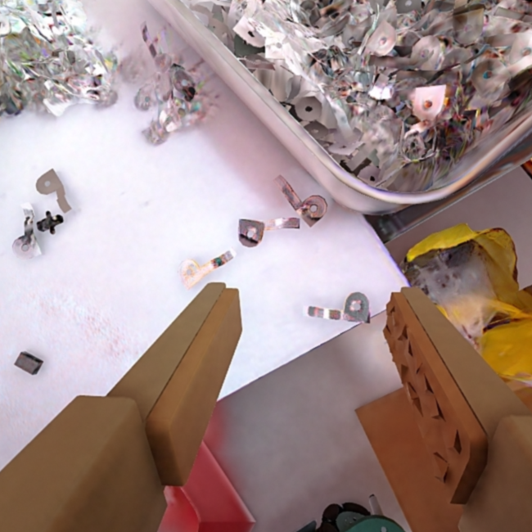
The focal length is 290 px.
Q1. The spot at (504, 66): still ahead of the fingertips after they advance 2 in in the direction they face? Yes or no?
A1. Yes

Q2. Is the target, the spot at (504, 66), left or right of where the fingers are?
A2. Right

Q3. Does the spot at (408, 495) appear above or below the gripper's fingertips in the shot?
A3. Below

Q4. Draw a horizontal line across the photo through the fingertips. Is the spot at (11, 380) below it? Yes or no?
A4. Yes

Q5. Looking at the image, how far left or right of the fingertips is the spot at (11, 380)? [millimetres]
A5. Left 121 mm

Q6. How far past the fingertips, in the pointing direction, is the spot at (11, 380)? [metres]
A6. Roughly 0.024 m

